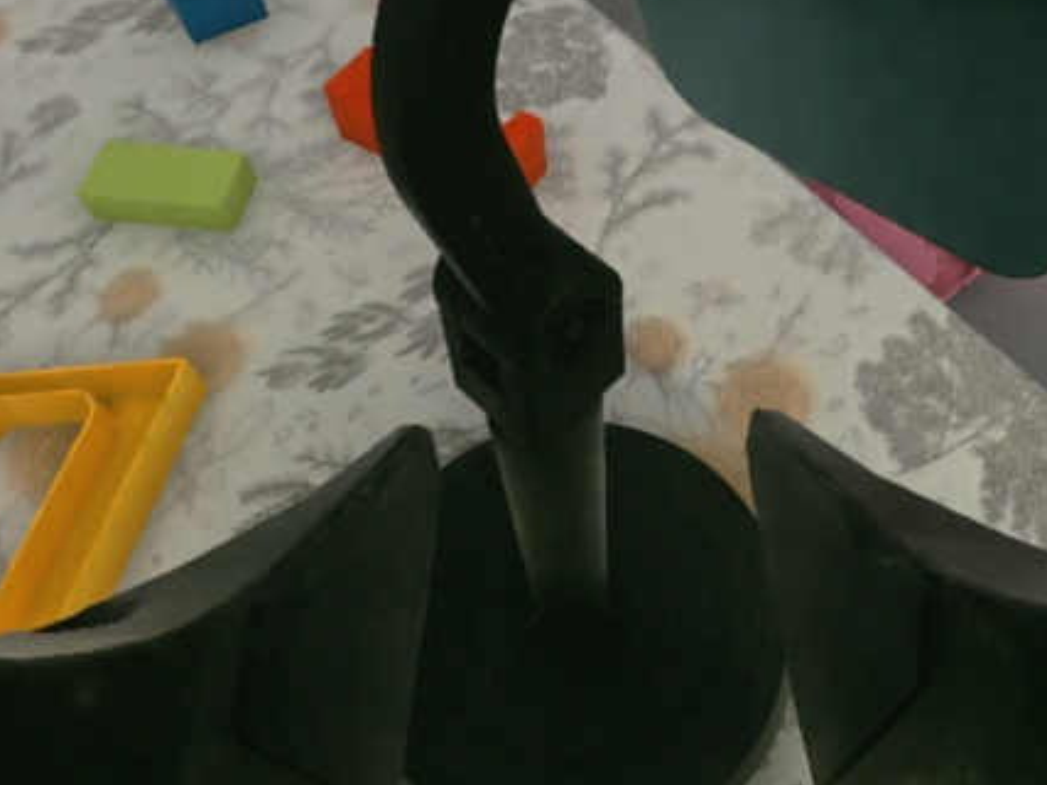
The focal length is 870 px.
How wide is the green block at pixel [192, 185] where the fingers would close on it? Answer: 2.9 centimeters.
which is nearer, the blue block at pixel [214, 11] or the green block at pixel [192, 185] Answer: The green block.
